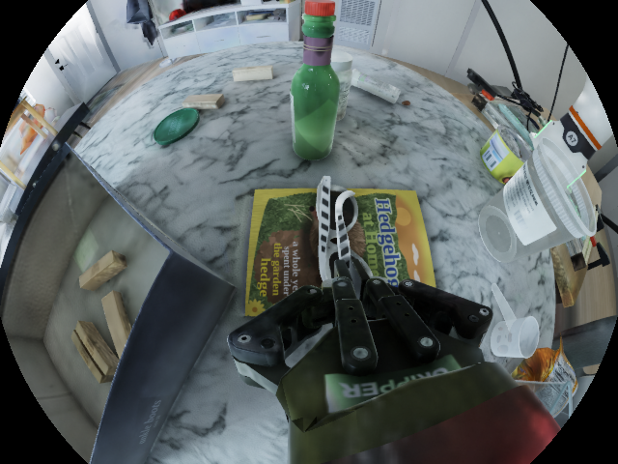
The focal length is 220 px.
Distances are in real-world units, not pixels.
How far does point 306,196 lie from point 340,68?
160 mm

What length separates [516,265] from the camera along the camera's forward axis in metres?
0.209

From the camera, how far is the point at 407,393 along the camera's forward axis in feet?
0.105

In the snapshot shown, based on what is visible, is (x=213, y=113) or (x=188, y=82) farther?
(x=188, y=82)

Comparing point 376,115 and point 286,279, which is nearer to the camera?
point 286,279

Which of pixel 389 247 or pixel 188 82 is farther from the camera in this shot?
pixel 188 82

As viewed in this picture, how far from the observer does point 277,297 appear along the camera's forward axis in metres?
0.187

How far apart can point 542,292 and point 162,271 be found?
44.4 cm

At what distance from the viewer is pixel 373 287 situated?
115mm

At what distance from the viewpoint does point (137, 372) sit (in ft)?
0.259

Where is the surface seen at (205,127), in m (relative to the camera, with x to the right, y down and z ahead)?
(-0.157, -0.159, 0.283)

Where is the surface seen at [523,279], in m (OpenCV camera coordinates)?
(0.303, 0.067, 0.201)

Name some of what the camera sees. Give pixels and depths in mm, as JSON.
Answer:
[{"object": "large clear cup", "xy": [543, 188], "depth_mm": 116}, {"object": "wooden block", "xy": [89, 330], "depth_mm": 147}, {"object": "green round lid", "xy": [182, 123], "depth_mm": 282}, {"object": "green sauce bottle", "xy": [314, 127], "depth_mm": 204}, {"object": "translucent measuring scoop", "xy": [522, 333], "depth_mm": 153}]

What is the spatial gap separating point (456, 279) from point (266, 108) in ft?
1.135

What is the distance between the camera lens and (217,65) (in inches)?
14.74

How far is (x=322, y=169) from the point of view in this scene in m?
0.252

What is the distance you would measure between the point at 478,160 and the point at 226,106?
425 mm

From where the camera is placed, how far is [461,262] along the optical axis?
0.691 feet
